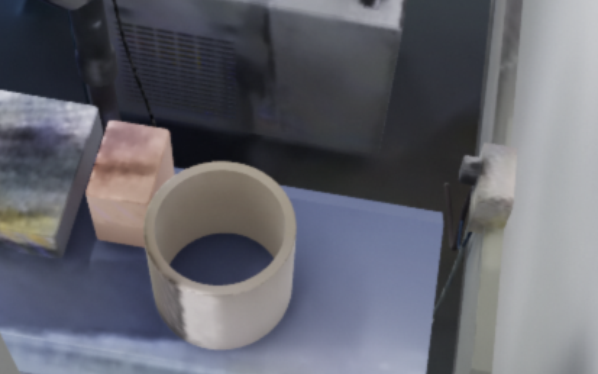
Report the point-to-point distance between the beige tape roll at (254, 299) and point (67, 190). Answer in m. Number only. 0.15
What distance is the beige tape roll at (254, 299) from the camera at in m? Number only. 0.61
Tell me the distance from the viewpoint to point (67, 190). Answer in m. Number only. 0.67
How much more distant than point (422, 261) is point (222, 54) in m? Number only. 1.12
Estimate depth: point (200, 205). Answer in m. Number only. 0.66
